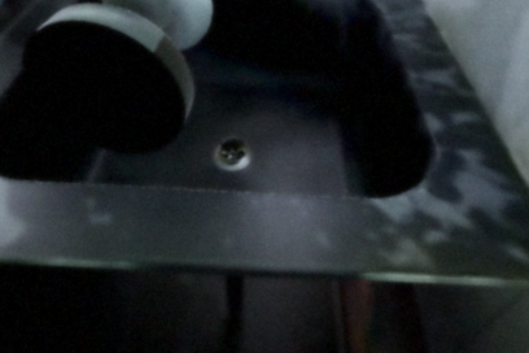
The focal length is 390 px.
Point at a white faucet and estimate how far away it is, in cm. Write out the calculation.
Pixel: (91, 74)
Edge pixels: (23, 71), (192, 84)
Span in the image = sqrt((192 - 23)^2 + (84 - 71)^2) = 169 px
Real span: about 7.0 cm
Distance from the camera = focal length * real span / span in the image = 390 * 7.0 / 169 = 16.2 cm
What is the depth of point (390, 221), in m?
0.321
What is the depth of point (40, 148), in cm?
48.8
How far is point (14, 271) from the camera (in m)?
0.530
